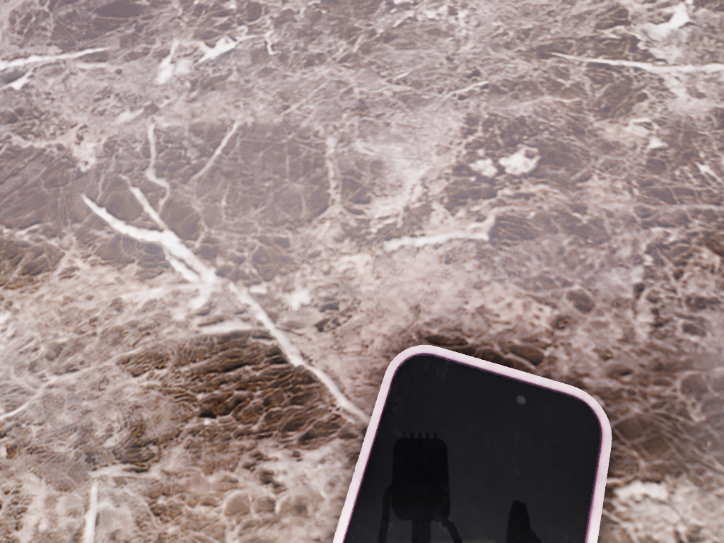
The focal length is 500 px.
How much farther off is the surface at [20, 110] than the surface at [312, 203] in m? Return JSON.
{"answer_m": 0.034}

What is the depth value of the pink phone case at [360, 467] in m? Return JSON.
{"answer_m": 0.164}

I'm wondering how far the pink phone case at [360, 467] is from the surface at [361, 23]. (in m) Return JSON.
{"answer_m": 0.207}

